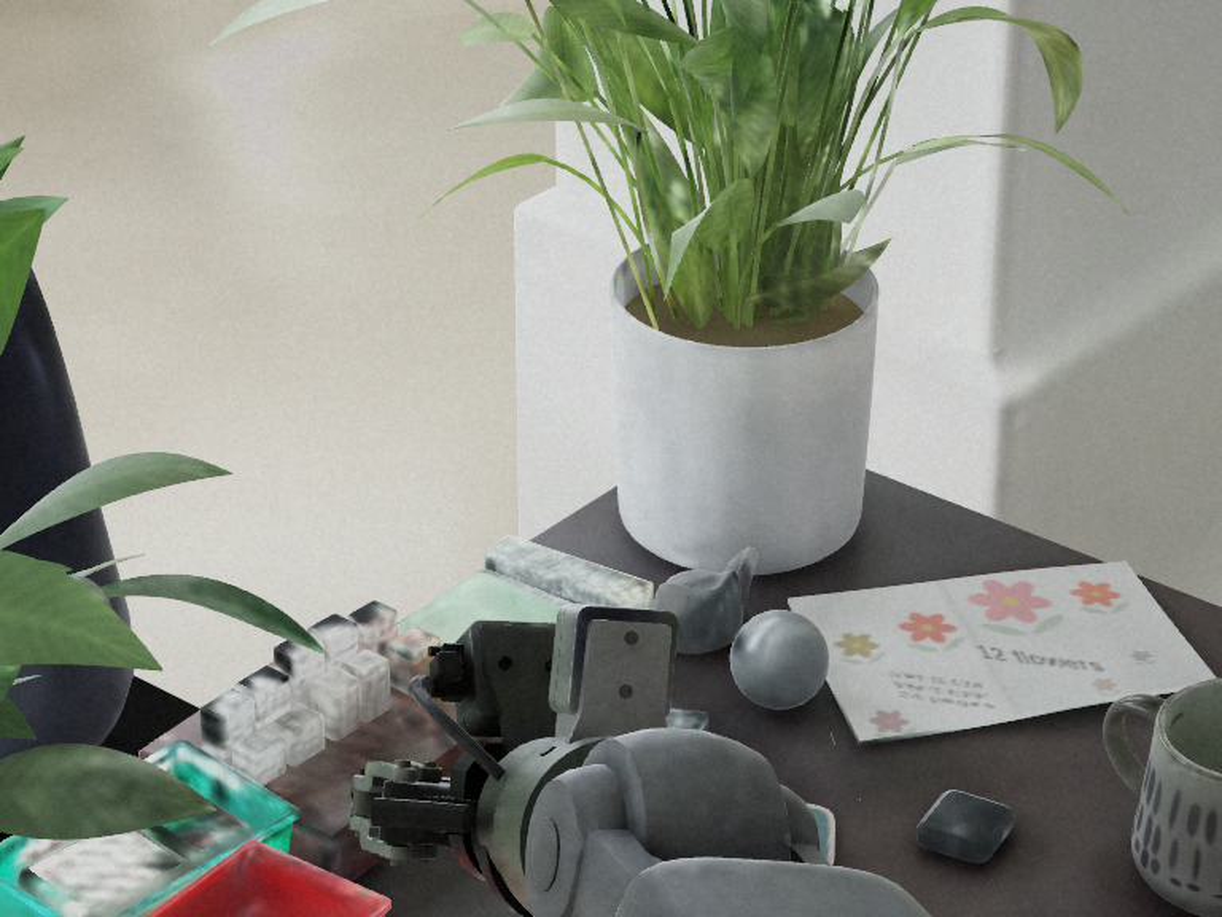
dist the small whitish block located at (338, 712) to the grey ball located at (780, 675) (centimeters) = 25
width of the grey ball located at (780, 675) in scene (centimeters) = 5
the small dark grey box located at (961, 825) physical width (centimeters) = 4
